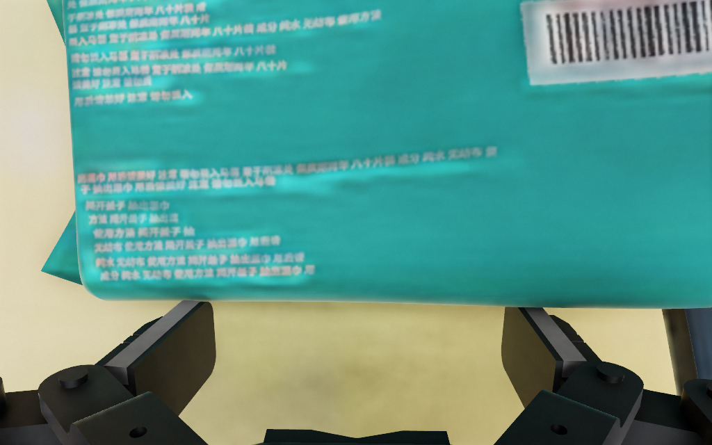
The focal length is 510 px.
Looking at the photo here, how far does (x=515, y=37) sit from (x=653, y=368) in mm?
137

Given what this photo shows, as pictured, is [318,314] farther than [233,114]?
Yes

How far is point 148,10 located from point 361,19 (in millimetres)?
57

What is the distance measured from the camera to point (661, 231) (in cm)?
11.1

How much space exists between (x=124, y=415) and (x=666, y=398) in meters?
0.10

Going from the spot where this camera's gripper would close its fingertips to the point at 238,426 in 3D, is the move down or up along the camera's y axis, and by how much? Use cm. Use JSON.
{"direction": "down", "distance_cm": 4.4}

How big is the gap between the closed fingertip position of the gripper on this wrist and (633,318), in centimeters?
10.6

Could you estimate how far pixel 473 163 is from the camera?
11.8cm

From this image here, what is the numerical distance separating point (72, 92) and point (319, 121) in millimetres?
70

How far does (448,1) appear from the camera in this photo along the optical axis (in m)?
0.12

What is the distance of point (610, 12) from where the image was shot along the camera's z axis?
0.368 ft

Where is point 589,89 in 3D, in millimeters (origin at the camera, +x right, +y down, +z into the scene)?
(52, -30, 113)

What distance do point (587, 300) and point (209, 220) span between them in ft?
0.31

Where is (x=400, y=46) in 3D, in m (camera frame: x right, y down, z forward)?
(0.011, -0.042, 0.121)

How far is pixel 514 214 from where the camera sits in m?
0.12

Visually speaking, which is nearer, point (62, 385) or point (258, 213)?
point (62, 385)

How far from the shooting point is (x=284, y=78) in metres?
0.13

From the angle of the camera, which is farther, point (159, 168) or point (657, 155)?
point (159, 168)

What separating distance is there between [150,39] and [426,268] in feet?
0.31

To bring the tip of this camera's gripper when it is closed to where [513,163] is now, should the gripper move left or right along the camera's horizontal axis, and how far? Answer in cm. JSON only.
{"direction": "right", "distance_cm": 3.6}

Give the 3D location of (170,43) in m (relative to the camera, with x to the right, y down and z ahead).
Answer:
(-0.049, -0.047, 0.132)

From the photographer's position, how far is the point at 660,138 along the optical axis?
0.363ft

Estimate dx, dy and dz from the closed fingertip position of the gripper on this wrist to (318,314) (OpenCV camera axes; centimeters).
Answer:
(-1.4, 0.5, 3.1)

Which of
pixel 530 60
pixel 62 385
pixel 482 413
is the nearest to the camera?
pixel 62 385

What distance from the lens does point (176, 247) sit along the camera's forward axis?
133mm

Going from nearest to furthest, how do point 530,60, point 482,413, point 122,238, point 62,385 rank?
point 62,385 → point 530,60 → point 122,238 → point 482,413

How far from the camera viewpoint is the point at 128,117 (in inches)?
5.30
